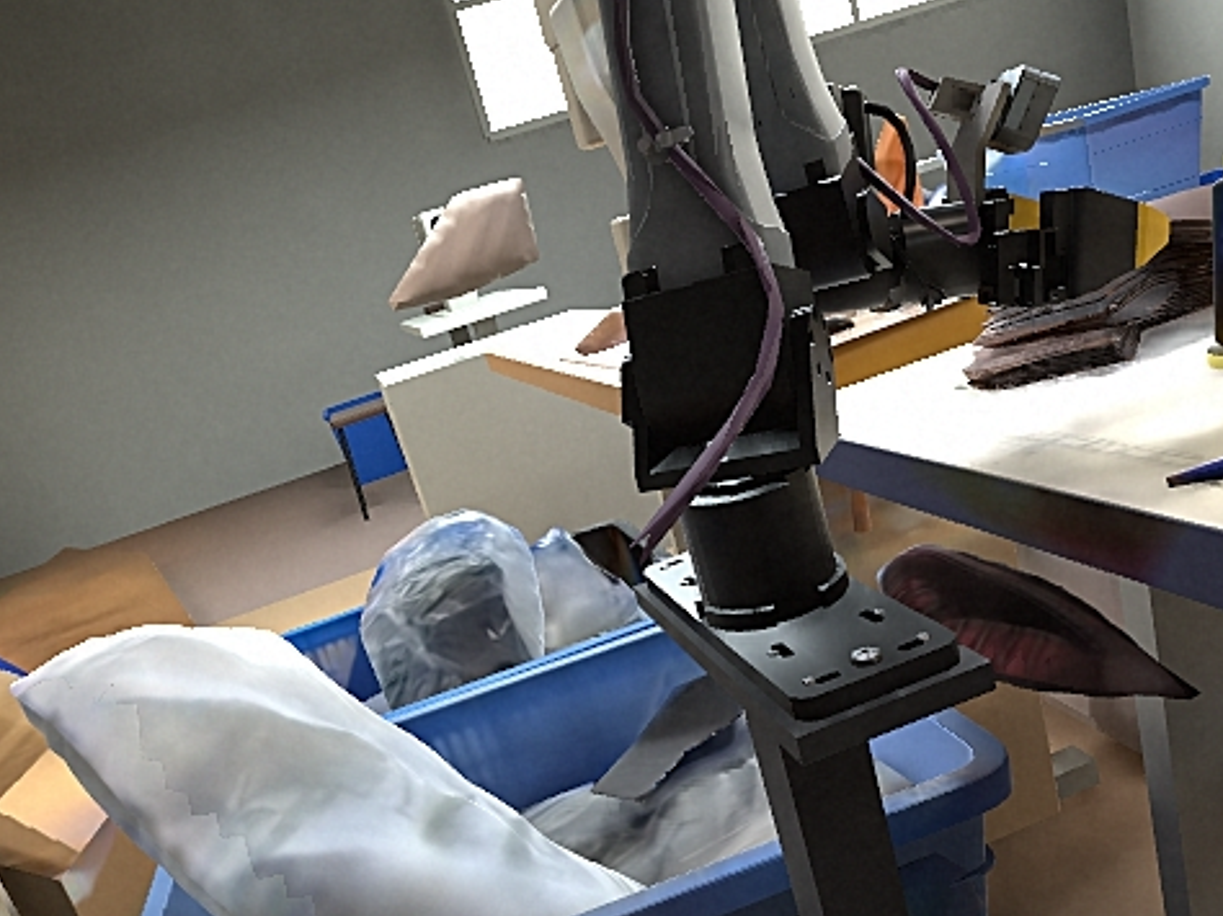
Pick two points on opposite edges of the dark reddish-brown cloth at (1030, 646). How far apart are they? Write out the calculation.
Actual span ≈ 6.4 cm
Edge pixels: (1008, 683), (1066, 591)
Apparent span = sqrt((1066 - 1008)^2 + (683 - 591)^2) = 109 px
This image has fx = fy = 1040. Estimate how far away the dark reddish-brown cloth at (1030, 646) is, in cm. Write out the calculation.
Depth = focal length * actual span / apparent span = 1040 * 6.4 / 109 = 61.1 cm
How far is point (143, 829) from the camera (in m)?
0.637
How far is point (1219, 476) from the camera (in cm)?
50.4
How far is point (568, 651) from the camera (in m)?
1.022
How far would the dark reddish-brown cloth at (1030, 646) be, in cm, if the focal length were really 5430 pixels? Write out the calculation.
Depth = focal length * actual span / apparent span = 5430 * 6.4 / 109 = 318.8 cm
